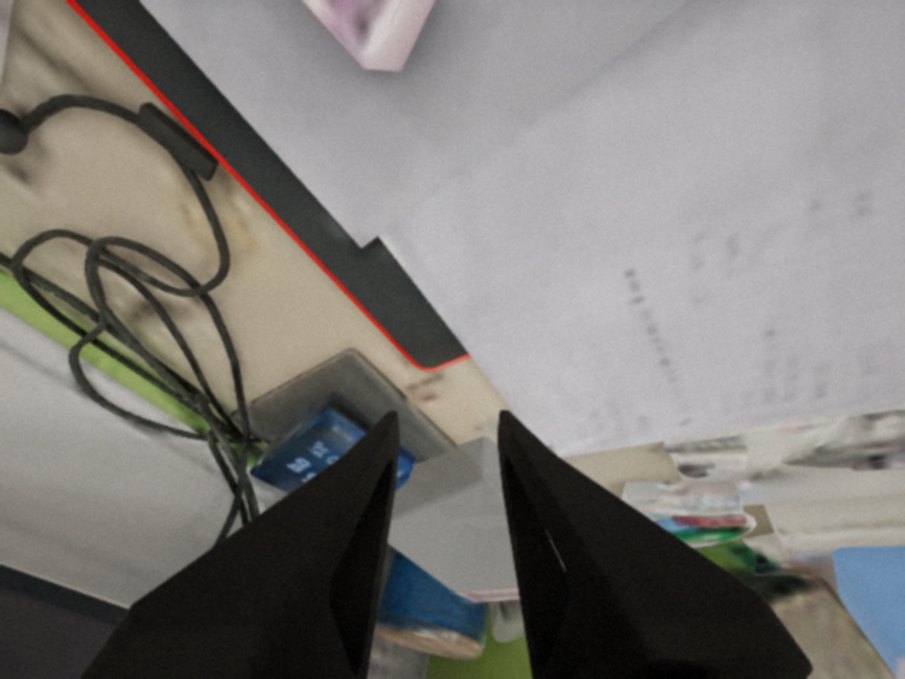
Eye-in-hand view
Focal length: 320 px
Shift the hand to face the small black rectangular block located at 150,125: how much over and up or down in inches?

About 5.4 inches left and 3.8 inches up.

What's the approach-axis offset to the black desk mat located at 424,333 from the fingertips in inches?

Roughly 3.7 inches.

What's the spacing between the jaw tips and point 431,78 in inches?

About 5.0 inches straight-line.

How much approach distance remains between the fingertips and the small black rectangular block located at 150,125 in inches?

It's 3.6 inches.

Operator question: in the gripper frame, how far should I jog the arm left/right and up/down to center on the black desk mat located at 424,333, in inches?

Go 0.6 inches left and 0.4 inches down.

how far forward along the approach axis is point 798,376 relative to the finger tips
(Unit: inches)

Close to 1.9 inches.

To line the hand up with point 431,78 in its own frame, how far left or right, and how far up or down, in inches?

The gripper should go 0.2 inches left and 4.3 inches up.

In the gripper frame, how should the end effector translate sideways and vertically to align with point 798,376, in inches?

In the end effector's frame, pointing the fingers straight at point 798,376 calls for a shift of 7.2 inches right and 0.6 inches down.

